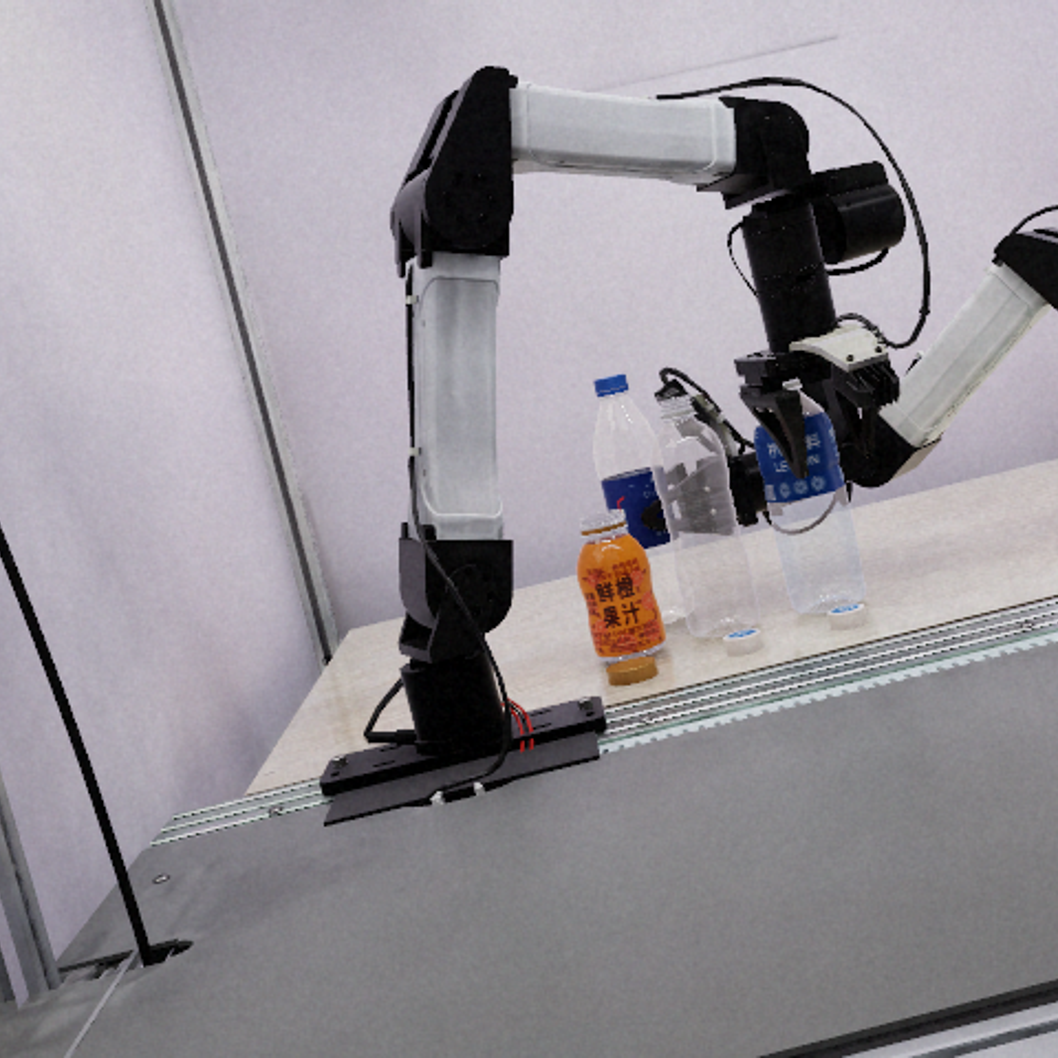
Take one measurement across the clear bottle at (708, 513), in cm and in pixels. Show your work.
Actual size ≈ 5.8 cm
Opposite edges: (666, 524), (733, 508)
Apparent size = √((733 - 666)² + (524 - 508)²) = 69 px
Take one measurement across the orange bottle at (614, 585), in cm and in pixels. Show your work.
Actual size ≈ 5.9 cm
Opposite edges: (582, 593), (652, 577)
Apparent size = √((652 - 582)² + (593 - 577)²) = 72 px
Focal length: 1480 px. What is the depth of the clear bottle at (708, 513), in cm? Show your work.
Depth = focal length × actual size / apparent size = 1480 × 5.8 / 69 = 124.4 cm
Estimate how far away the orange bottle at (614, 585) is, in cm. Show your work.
Depth = focal length × actual size / apparent size = 1480 × 5.9 / 72 = 121.3 cm
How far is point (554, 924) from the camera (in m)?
0.690
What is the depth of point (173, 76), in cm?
170.0
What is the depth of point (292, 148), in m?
1.749
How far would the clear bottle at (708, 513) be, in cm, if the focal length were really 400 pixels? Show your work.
Depth = focal length × actual size / apparent size = 400 × 5.8 / 69 = 33.6 cm
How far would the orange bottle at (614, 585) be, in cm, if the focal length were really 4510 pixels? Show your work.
Depth = focal length × actual size / apparent size = 4510 × 5.9 / 72 = 369.6 cm
